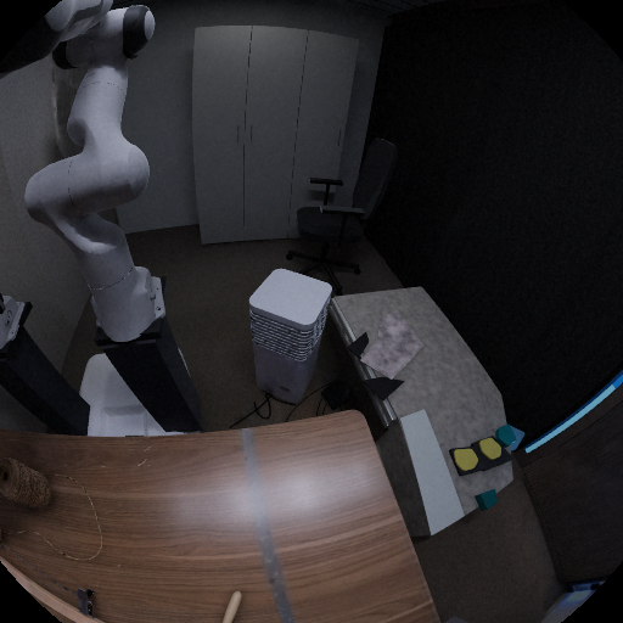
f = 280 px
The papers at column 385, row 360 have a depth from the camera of 127.8 centimetres.
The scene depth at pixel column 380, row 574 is 26.8 centimetres.
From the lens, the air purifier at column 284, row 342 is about 106.3 centimetres away.
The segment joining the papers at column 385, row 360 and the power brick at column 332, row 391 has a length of 33.8 centimetres.
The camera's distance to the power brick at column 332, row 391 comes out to 142.3 centimetres.
